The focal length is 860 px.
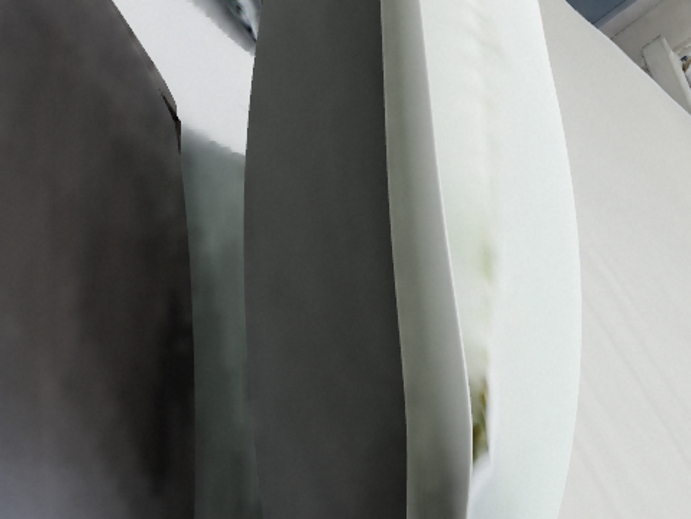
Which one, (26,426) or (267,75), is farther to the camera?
(26,426)

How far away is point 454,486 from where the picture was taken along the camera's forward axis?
0.07 m

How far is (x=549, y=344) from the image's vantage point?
0.10 meters

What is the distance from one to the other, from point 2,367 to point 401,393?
0.522ft

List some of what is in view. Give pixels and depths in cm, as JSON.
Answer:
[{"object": "cushion", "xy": [352, 104], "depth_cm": 10.0}]

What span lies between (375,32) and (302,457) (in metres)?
0.06

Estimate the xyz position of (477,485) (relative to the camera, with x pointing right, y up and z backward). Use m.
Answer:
(0.011, -0.019, -0.074)

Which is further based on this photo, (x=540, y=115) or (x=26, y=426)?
(x=26, y=426)

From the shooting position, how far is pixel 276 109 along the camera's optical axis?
0.456ft

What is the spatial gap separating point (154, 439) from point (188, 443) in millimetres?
52

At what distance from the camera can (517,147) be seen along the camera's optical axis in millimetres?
107

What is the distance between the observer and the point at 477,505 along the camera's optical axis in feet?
0.25

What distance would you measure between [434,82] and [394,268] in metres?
0.03

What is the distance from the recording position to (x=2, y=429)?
0.20 m

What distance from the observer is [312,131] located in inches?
4.34

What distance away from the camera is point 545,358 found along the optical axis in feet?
0.32

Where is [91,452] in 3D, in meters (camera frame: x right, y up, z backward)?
(-0.070, -0.053, -0.233)

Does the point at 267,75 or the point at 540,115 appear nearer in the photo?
the point at 540,115
